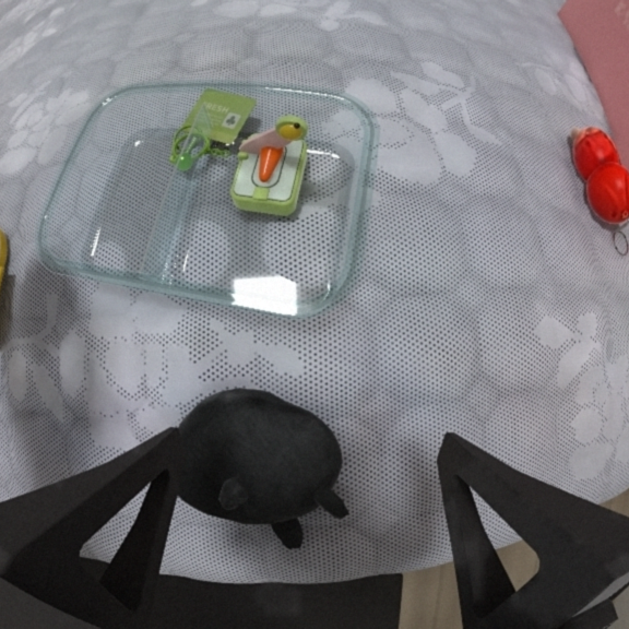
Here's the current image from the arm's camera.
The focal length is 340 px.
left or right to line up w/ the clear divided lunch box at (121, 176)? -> Left
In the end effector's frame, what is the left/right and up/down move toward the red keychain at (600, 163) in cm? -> 25 centimeters right, 13 centimeters up
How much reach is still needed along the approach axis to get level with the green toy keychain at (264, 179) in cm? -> 12 centimeters
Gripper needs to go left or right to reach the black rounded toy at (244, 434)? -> Left
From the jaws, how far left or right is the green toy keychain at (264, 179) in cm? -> 3 centimeters left
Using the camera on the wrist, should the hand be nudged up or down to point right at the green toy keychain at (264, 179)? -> Up
